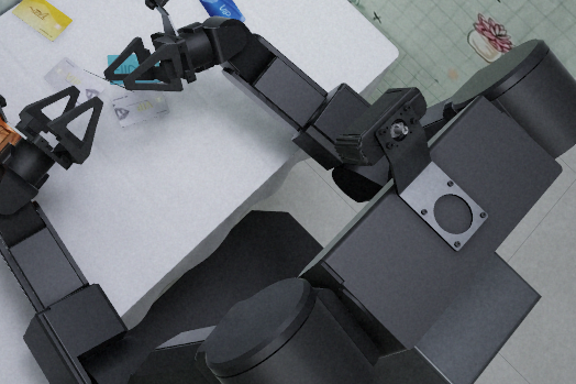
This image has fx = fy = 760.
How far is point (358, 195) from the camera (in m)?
1.209
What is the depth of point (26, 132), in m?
1.030
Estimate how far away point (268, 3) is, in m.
1.370
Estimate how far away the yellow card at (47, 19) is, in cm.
131.8
